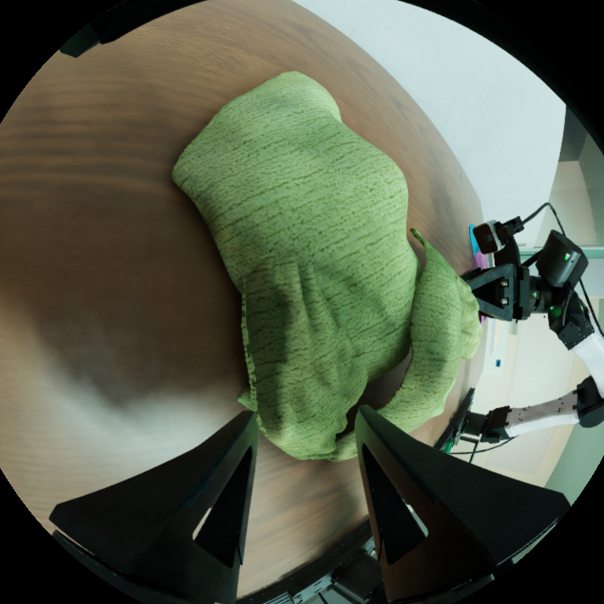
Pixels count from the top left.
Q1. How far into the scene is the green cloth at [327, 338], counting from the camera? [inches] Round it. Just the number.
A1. 4

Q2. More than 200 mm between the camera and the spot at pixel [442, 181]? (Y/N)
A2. Y

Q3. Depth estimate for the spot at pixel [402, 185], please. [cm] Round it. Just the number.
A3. 10

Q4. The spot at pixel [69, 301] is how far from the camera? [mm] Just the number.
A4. 67

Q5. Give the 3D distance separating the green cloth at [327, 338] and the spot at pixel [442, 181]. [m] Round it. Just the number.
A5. 0.44

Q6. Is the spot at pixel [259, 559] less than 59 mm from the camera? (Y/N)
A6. N

